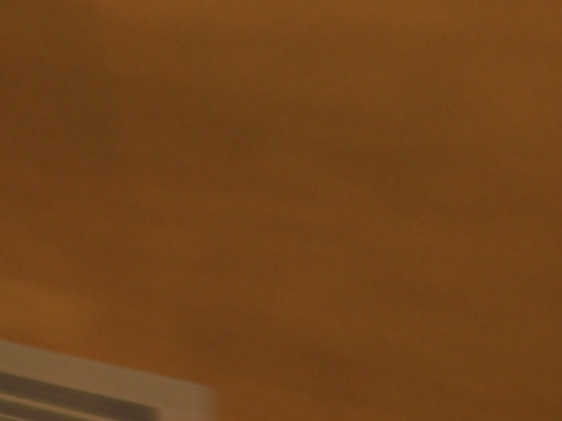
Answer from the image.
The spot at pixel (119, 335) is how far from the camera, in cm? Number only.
12.7
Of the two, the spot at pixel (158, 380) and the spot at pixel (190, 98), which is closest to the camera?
spot at pixel (190, 98)
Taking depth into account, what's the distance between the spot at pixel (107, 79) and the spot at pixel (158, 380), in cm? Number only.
5.8
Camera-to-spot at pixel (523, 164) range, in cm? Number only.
9.4
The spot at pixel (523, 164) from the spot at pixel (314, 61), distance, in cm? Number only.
3.0
